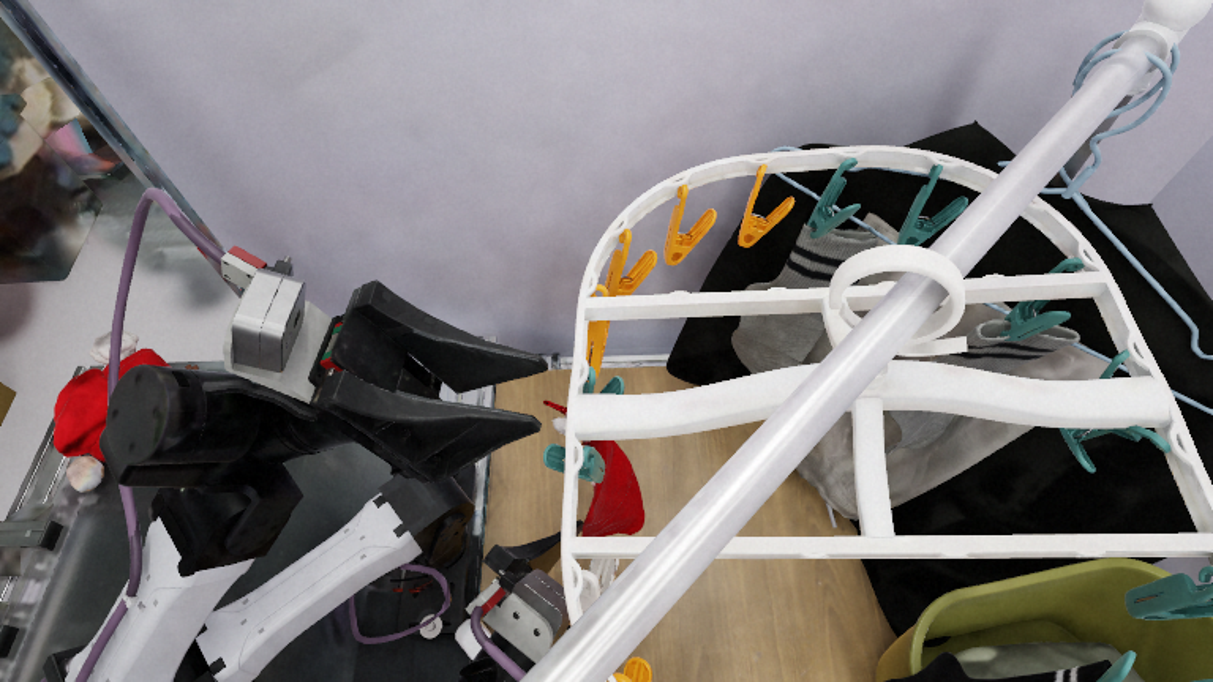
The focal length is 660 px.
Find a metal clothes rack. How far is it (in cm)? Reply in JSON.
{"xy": [716, 509], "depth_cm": 23.6}
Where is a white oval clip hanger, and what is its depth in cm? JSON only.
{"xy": [953, 382], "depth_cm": 34.0}
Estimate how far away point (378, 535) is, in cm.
64.4
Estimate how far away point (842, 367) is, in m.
0.265
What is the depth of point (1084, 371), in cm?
52.1
